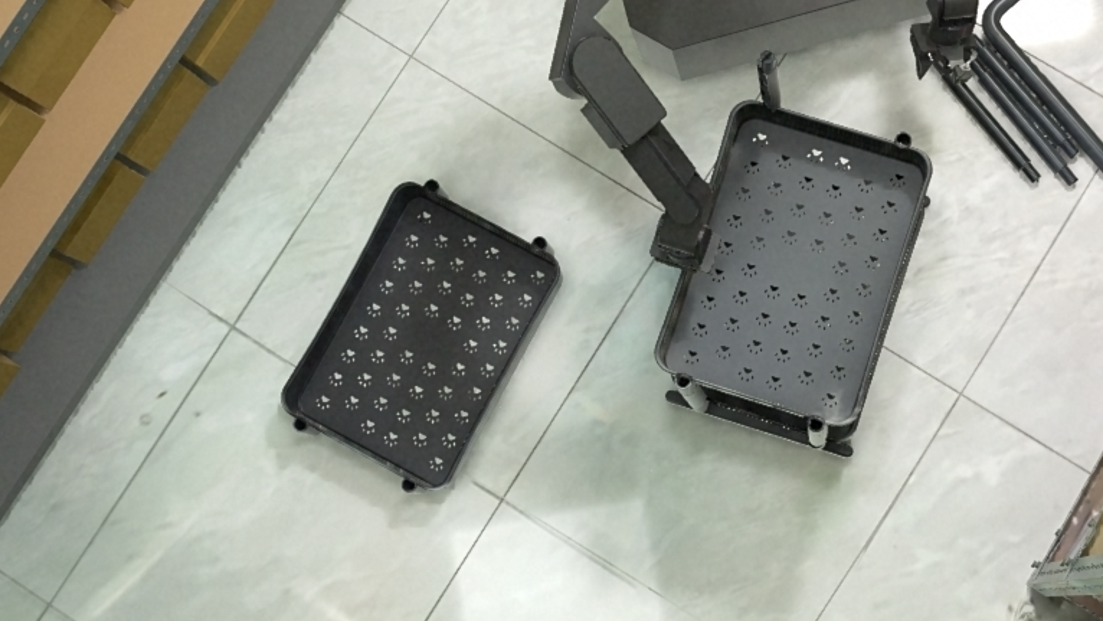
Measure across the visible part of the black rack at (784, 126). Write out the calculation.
Real size ≈ 47.5 cm
Edges: (750, 400), (837, 124)
Size in the image = √((837 - 750)² + (400 - 124)²) = 289 px
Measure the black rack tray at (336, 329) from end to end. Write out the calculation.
Real size ≈ 49.1 cm
Edges: (358, 453), (487, 220)
Size in the image = √((487 - 358)² + (453 - 220)²) = 266 px
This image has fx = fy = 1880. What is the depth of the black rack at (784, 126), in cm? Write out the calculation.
Distance from the camera = focal length × real size / size in the image = 1880 × 47.5 / 289 = 309.0 cm
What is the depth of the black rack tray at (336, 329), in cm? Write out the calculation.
Distance from the camera = focal length × real size / size in the image = 1880 × 49.1 / 266 = 347.0 cm
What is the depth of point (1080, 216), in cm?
343.2
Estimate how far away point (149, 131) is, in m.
3.35
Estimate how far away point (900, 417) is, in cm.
340.4
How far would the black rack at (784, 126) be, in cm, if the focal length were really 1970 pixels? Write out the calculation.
Distance from the camera = focal length × real size / size in the image = 1970 × 47.5 / 289 = 323.8 cm
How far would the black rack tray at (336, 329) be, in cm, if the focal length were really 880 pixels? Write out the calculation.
Distance from the camera = focal length × real size / size in the image = 880 × 49.1 / 266 = 162.4 cm
